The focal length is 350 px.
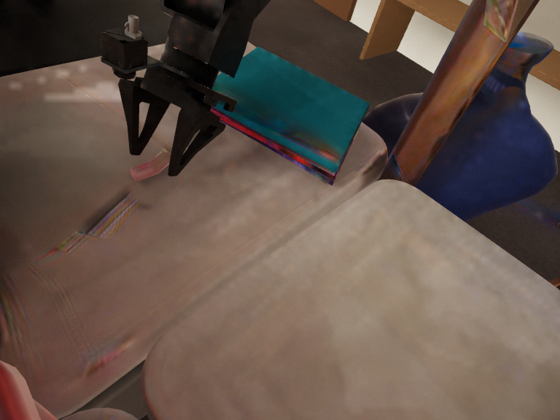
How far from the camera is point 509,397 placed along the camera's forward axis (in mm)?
312

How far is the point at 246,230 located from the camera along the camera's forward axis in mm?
370

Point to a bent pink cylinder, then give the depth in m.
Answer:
(152,167), 0.384 m

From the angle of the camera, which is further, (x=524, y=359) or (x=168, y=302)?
(x=524, y=359)

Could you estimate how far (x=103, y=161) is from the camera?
15.60 inches

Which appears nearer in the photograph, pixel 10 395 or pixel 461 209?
pixel 10 395

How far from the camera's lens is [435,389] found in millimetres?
305

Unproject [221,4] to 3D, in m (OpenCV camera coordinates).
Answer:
(-0.053, -0.185, 0.311)

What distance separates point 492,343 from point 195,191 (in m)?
0.348

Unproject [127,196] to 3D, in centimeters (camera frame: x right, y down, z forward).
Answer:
(-16.4, -1.5, 37.2)

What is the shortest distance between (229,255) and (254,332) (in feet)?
0.271

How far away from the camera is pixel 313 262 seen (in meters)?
0.357

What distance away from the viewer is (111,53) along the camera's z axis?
0.264 m

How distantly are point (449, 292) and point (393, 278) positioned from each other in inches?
2.50

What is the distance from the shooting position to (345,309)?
1.104 feet

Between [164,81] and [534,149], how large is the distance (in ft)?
1.749

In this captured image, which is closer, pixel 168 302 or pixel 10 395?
pixel 10 395

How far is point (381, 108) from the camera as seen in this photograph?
2.174 ft
